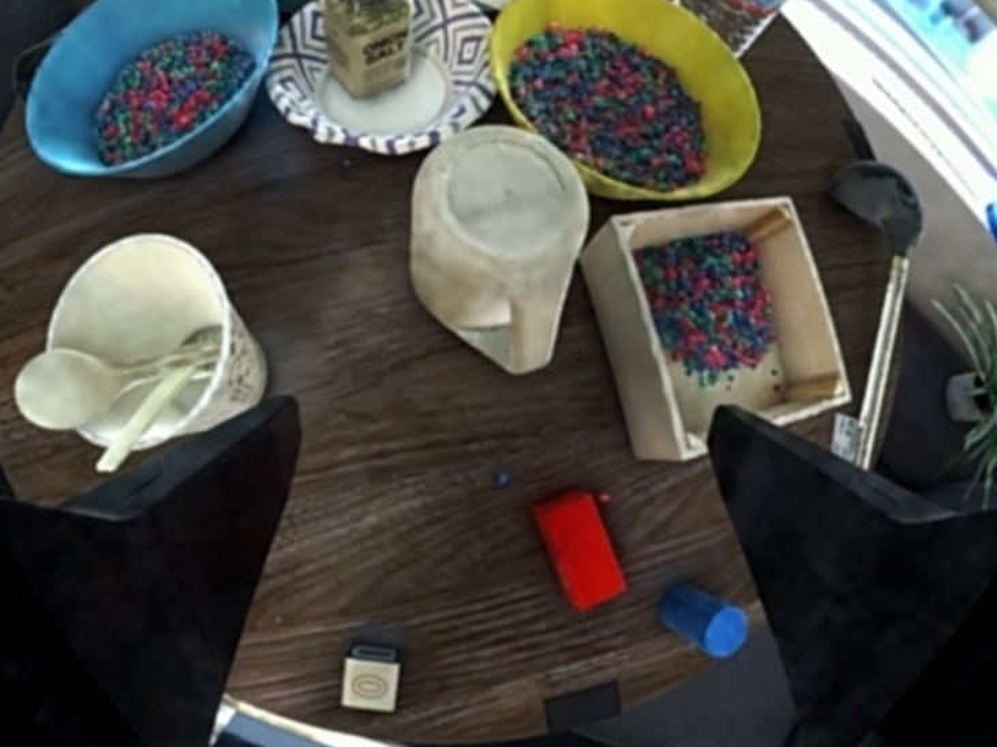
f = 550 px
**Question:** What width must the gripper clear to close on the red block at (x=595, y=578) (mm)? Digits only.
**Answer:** 34

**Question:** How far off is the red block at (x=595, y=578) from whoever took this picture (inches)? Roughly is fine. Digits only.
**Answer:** 11

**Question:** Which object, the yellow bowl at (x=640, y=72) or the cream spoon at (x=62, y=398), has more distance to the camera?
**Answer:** yellow bowl

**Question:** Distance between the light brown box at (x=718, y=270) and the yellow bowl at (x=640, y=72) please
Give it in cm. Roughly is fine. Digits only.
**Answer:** 15

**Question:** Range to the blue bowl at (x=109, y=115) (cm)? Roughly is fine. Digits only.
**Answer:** 28

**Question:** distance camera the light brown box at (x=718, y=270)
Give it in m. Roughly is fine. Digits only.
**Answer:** 0.32

